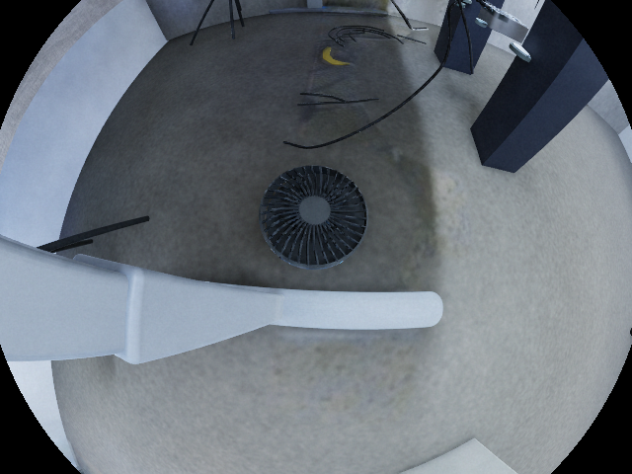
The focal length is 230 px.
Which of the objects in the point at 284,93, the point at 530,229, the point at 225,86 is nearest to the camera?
the point at 530,229

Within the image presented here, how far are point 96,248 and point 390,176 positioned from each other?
3.096 ft

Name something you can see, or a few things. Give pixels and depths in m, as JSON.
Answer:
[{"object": "fan", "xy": [300, 215], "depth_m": 0.407}]

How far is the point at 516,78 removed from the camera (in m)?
0.290

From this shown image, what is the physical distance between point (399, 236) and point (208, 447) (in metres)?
0.707

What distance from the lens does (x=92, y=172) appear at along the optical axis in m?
0.631

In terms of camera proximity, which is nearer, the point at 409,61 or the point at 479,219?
the point at 479,219

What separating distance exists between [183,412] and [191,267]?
0.382 meters

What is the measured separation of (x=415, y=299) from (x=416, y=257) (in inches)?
3.91

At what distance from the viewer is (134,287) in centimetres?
8.2

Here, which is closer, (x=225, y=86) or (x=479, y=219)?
(x=479, y=219)

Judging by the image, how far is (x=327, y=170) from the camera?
1.457ft

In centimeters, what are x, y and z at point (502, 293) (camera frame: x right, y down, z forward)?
(45.5, 13.9, 42.1)

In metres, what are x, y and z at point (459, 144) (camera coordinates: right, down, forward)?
(0.416, -0.267, 0.538)

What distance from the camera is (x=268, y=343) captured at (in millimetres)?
434

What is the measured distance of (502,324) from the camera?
40.1 centimetres

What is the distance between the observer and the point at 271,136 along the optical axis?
573 millimetres

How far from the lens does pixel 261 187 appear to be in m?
0.532
